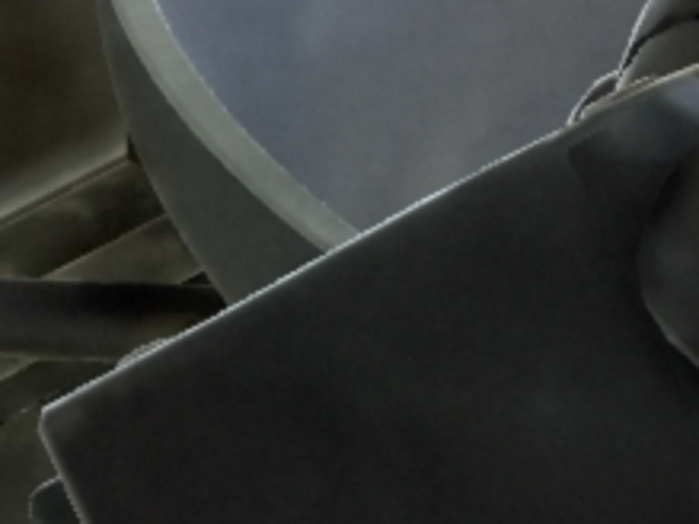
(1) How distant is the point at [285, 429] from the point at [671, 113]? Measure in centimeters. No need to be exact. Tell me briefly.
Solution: Somewhere around 4cm.
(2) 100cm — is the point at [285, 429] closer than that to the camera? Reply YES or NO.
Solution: YES.
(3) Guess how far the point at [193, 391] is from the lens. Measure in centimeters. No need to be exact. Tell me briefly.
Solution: About 45cm from the camera.
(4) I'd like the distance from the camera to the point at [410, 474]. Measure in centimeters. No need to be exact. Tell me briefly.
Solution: The point at [410, 474] sits about 44cm away.
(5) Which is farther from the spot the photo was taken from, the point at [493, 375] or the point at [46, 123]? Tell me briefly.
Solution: The point at [46, 123] is the farther one.
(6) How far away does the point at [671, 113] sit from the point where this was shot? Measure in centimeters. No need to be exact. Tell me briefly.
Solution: About 43cm.
